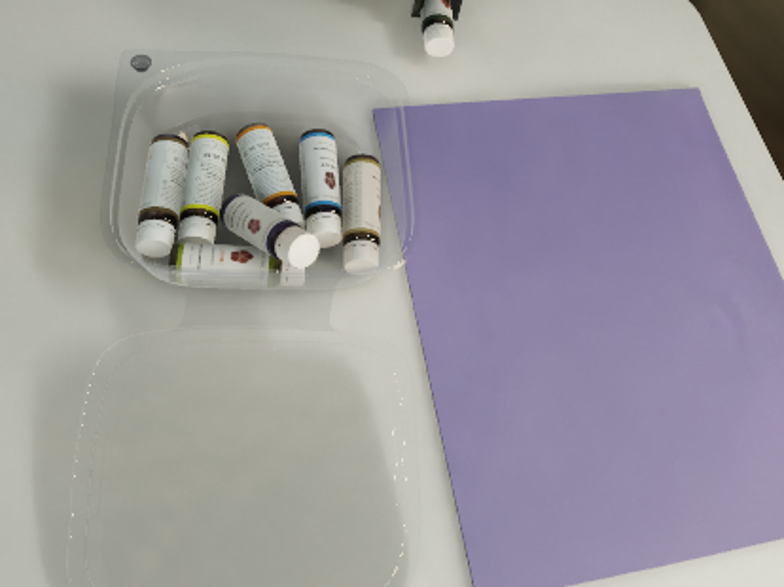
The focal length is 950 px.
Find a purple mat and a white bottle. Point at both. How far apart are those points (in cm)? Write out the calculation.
Purple mat: pixel (648, 366), depth ~ 59.2 cm
White bottle: pixel (165, 207), depth ~ 56.6 cm
Difference across the image ~ 31.1 cm
Depth difference = 59.2 - 56.6 = 2.6 cm
Straight-line distance = sqrt(difference across the image**2 + depth difference**2) = sqrt(31.1**2 + 2.6**2) = 31.2 cm
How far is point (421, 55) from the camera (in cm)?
70.9
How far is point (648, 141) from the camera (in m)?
0.699
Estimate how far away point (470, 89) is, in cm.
69.9
